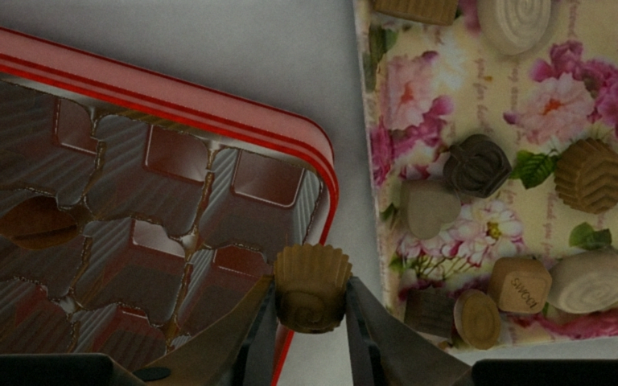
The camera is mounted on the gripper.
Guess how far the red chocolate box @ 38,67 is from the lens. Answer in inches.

I'd estimate 6.1 inches.

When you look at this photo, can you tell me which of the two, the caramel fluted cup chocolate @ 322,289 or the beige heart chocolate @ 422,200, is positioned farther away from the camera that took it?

The more distant is the beige heart chocolate.

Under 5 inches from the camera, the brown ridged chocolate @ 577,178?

No.

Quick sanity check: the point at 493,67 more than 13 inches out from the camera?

No.

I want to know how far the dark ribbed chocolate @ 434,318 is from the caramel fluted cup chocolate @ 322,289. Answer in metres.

Straight line: 0.113 metres.

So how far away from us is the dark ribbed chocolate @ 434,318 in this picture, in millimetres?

Somewhere near 220 millimetres.

